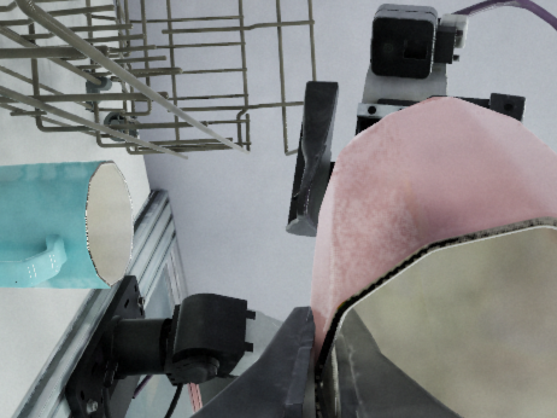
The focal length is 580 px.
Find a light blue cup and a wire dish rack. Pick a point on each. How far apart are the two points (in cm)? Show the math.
Light blue cup: at (35, 204), depth ≈ 34.1 cm
Wire dish rack: at (123, 126), depth ≈ 43.1 cm
Gap across the image ≈ 6.7 cm
Depth gap = 43.1 - 34.1 = 9.0 cm
Distance = √(gap across the image² + depth gap²) = √(6.7² + 9.0²) = 11.2 cm
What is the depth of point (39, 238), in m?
0.340
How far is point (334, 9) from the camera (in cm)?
77.4
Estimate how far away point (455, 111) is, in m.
0.162
